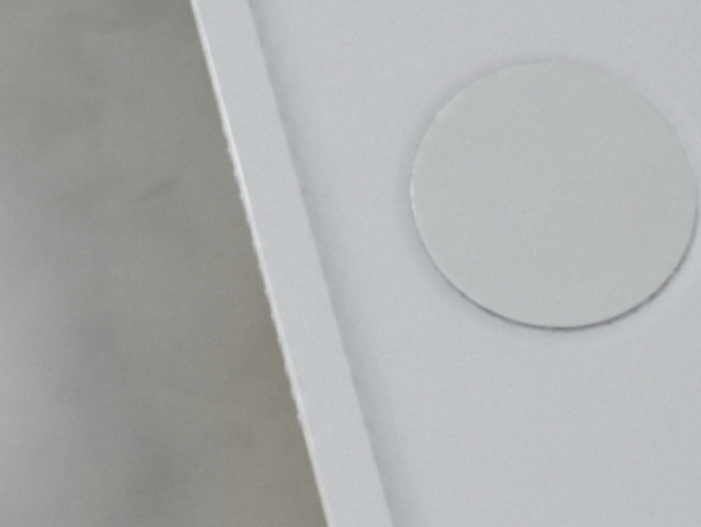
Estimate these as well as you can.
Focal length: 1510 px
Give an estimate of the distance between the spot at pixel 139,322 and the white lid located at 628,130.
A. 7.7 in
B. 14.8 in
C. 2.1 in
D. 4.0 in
A.
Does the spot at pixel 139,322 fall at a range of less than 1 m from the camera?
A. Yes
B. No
A.
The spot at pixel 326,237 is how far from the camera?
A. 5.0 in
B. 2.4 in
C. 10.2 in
C.
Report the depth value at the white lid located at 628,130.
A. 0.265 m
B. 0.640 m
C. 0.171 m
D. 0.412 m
A.
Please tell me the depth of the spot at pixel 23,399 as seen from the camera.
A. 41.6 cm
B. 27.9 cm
A.
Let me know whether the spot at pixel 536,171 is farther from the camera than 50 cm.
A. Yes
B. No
B.
